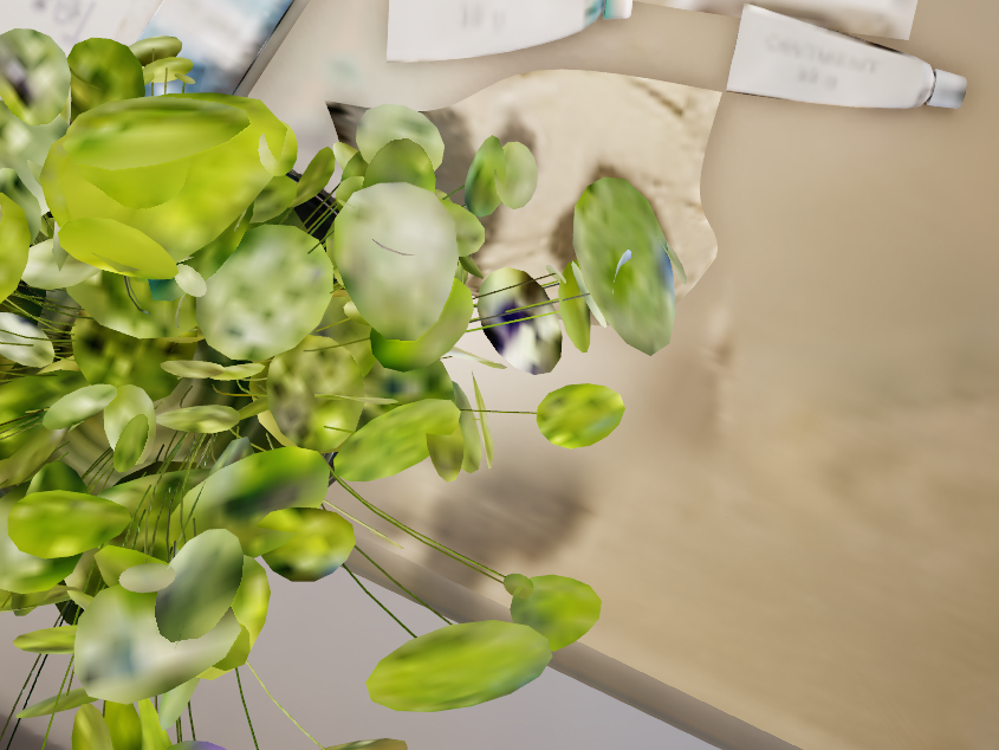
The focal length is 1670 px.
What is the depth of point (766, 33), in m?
0.680
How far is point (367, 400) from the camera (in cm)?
50.2
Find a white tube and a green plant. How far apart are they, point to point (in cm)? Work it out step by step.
White tube: at (766, 41), depth ~ 68.0 cm
Green plant: at (173, 402), depth ~ 58.8 cm
Difference in the image plane ~ 26.3 cm
Depth difference = 68.0 - 58.8 = 9.2 cm
Straight-line distance = sqrt(difference in the image plane**2 + depth difference**2) = sqrt(26.3**2 + 9.2**2) = 27.9 cm
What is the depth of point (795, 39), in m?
0.680
